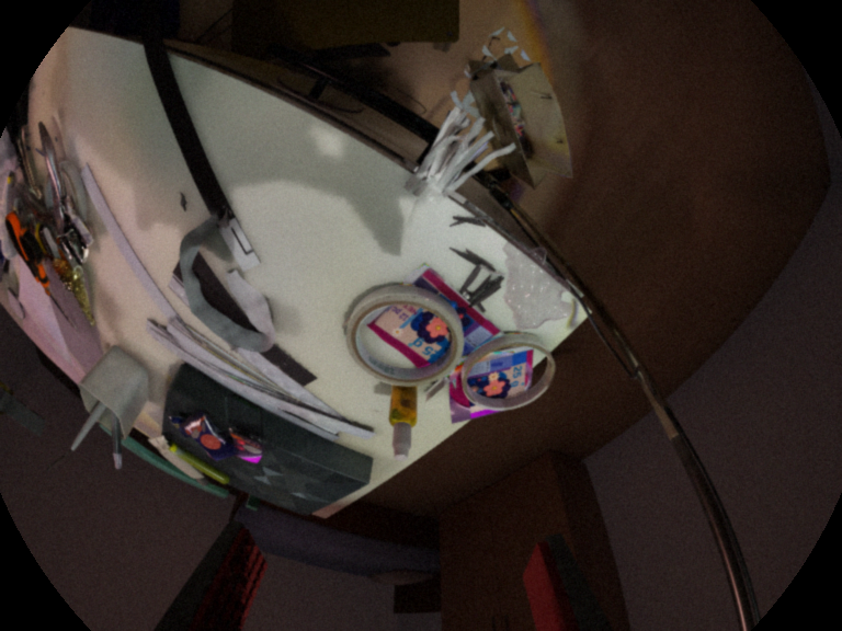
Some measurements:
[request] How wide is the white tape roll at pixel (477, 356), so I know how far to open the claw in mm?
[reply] 84
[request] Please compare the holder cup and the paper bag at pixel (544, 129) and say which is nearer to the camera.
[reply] holder cup
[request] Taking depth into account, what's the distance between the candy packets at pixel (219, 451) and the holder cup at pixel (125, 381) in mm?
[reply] 155
